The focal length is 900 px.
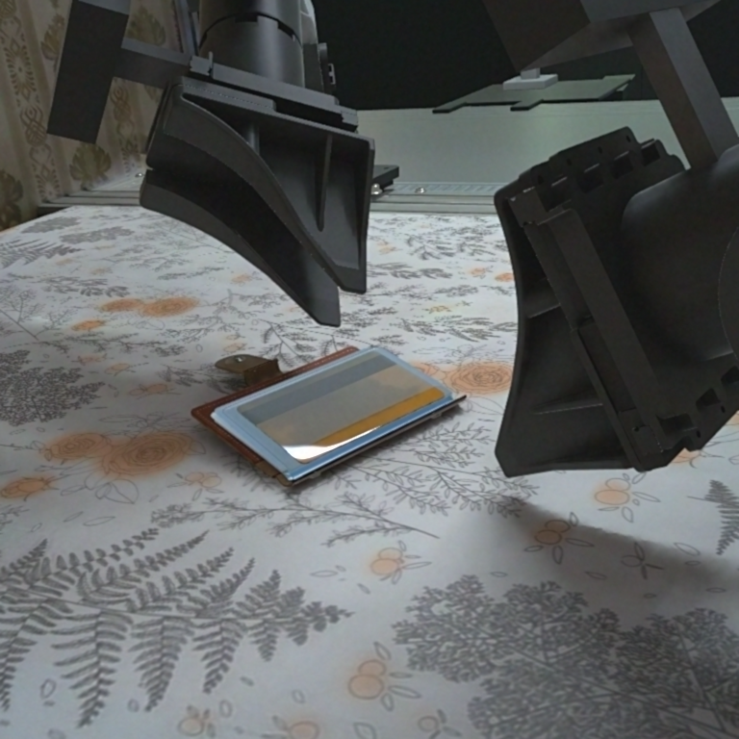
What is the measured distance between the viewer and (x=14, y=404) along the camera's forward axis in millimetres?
499

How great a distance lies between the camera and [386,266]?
26.14 inches

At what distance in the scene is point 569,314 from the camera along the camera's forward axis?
11.28 inches

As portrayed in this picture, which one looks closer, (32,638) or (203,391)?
(32,638)

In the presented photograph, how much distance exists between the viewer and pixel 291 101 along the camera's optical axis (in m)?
0.44

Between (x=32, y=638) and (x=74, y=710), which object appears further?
(x=32, y=638)

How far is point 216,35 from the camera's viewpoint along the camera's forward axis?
471 mm

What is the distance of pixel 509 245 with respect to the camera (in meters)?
0.29

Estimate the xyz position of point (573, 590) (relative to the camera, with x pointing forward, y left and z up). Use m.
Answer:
(0.304, -0.068, -0.074)

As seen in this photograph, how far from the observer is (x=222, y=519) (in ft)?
1.21

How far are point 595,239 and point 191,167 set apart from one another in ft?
0.86

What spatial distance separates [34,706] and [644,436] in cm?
20.5

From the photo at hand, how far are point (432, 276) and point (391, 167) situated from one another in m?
0.30

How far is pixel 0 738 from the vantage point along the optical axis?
0.27m

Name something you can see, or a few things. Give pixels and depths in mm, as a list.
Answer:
- brown card holder (248, 427): 406 mm

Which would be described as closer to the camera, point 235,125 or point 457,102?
point 235,125

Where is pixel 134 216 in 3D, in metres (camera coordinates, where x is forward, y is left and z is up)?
(0.906, 0.236, 0.153)

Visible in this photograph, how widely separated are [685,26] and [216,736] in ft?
0.81
